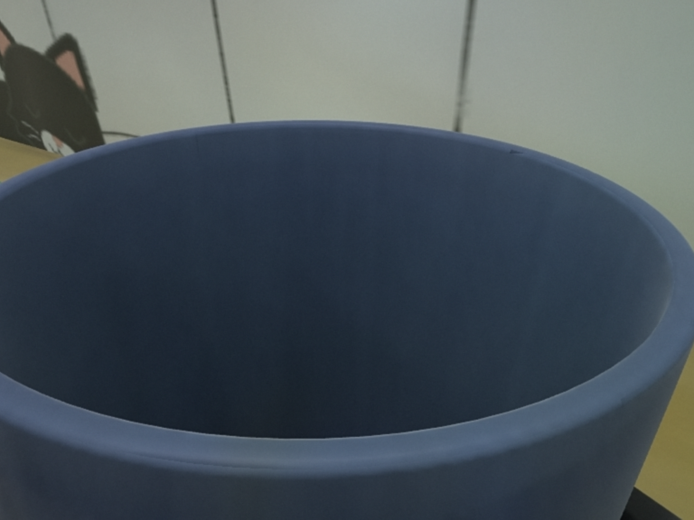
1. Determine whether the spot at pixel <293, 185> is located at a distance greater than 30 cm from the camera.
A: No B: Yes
A
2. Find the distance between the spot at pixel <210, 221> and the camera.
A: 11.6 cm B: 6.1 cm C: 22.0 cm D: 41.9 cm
A
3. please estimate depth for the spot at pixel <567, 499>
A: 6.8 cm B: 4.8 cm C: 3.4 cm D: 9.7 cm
B
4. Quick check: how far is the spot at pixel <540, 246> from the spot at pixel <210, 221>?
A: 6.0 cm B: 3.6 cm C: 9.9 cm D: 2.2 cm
A
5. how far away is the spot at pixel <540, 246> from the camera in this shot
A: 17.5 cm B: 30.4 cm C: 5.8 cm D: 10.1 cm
D
